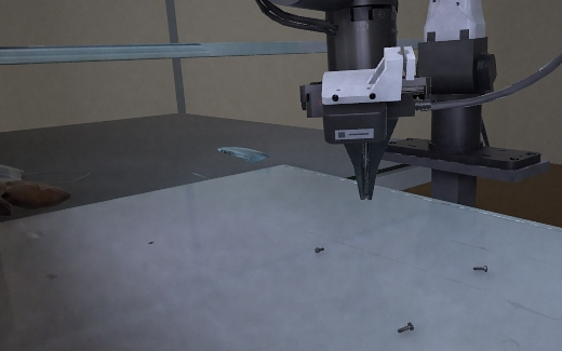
[request] Looking at this photo, what's the depth of the surface at (527,153) in millimetres?
[reply] roughly 550 millimetres
[request] I'd like the distance from the camera to the surface at (468,96). In millimetres, please.
[reply] roughly 571 millimetres
[request] Pick the nearer of the surface at (425,54) and the surface at (333,51).
[reply] the surface at (333,51)
[request] Work out how far the surface at (400,62) is from the surface at (425,54). In millimetres, please.
[reply] roughly 304 millimetres
[request] Depth estimate for the surface at (400,62), please. In millimetres, please.
[reply] roughly 285 millimetres
[request] How far do you reckon the surface at (396,68) is from the surface at (333,51) in millimetres?
[reply] roughly 94 millimetres
